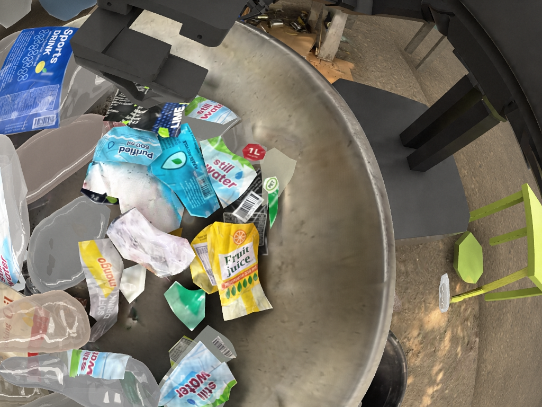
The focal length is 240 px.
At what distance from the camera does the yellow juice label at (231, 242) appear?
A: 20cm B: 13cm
A: 20cm

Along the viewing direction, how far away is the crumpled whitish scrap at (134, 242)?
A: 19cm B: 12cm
A: 19cm

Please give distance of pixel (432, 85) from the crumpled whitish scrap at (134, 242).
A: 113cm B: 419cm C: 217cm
C: 217cm

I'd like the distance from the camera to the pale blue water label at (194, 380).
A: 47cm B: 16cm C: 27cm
B: 16cm

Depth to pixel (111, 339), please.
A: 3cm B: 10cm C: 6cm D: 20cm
D: 20cm

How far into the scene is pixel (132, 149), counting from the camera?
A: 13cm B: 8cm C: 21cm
C: 21cm

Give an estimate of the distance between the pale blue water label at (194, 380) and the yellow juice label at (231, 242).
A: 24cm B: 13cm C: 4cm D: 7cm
B: 13cm

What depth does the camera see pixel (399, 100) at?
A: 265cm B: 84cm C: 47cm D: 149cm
B: 84cm

